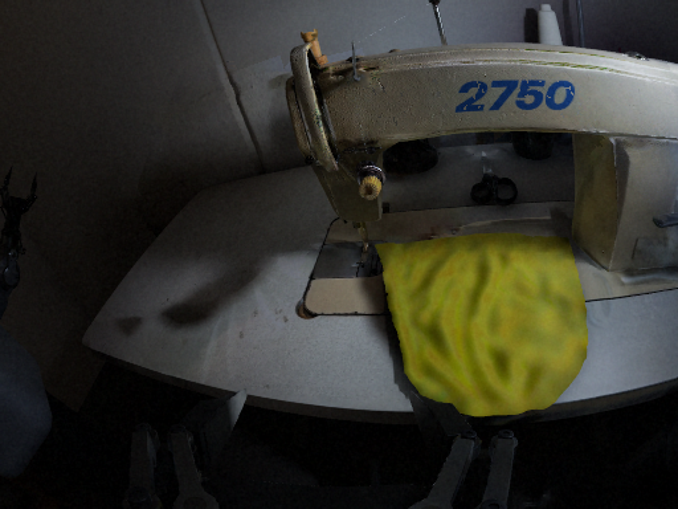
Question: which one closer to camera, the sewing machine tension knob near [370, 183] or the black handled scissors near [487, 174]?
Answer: the sewing machine tension knob

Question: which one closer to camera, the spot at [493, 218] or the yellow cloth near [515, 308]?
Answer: the yellow cloth near [515, 308]

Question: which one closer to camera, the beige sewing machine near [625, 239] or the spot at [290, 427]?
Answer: the beige sewing machine near [625, 239]

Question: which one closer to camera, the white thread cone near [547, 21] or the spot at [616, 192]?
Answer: the spot at [616, 192]

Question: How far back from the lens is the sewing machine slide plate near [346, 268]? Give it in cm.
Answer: 37.7 centimetres

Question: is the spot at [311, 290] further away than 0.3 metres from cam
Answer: yes

